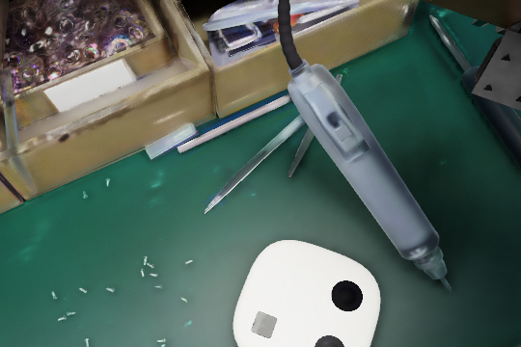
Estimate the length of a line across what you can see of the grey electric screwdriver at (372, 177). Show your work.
Physical size ≈ 3.3 cm
Edge pixels: (355, 190), (392, 164)
Size in pixels = √((392 - 355)² + (190 - 164)²) = 45 px
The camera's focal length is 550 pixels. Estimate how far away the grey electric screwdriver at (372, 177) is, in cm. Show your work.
Distance = focal length × physical size / size in pixels = 550 × 3.3 / 45 = 40.3 cm
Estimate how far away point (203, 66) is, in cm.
48.9
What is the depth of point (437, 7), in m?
0.567
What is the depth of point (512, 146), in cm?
48.0
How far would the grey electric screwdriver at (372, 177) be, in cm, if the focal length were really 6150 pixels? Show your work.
Distance = focal length × physical size / size in pixels = 6150 × 3.3 / 45 = 451.0 cm
